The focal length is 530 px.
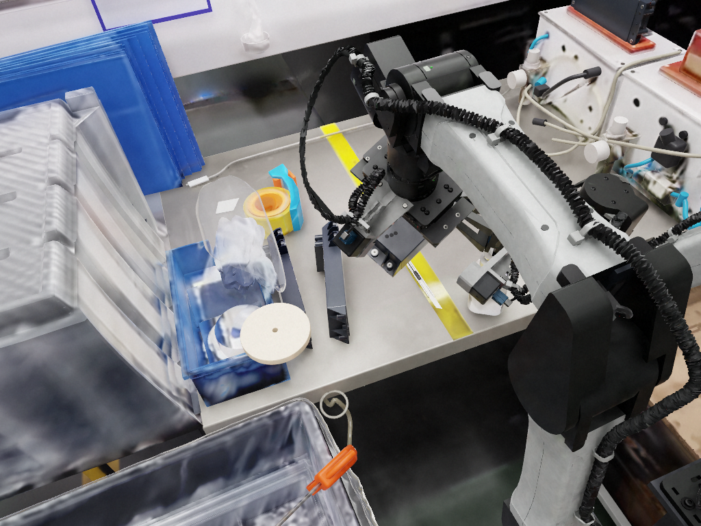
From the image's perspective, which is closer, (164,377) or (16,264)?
(16,264)

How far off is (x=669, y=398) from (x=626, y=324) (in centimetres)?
5.6

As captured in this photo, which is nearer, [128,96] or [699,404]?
[699,404]

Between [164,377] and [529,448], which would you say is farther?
[164,377]

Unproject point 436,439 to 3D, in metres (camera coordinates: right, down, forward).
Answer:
(0.236, 0.484, 1.443)

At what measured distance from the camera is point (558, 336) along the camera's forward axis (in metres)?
0.32

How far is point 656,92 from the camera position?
94.6cm

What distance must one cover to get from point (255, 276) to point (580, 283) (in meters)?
0.57

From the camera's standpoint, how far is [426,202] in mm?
588

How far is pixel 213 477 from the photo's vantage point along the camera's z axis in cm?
80.2

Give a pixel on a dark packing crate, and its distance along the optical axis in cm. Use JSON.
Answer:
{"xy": [284, 427], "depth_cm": 78.9}

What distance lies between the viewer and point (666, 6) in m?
1.82

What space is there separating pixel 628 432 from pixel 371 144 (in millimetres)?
969

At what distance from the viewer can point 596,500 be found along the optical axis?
1.30 meters

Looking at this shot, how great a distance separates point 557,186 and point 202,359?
61.8 cm

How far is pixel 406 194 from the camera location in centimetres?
57.2

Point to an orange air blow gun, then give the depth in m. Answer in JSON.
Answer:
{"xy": [331, 471], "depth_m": 0.635}

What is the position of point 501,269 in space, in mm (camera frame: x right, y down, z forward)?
(193, 8, 671)

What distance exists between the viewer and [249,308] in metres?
0.79
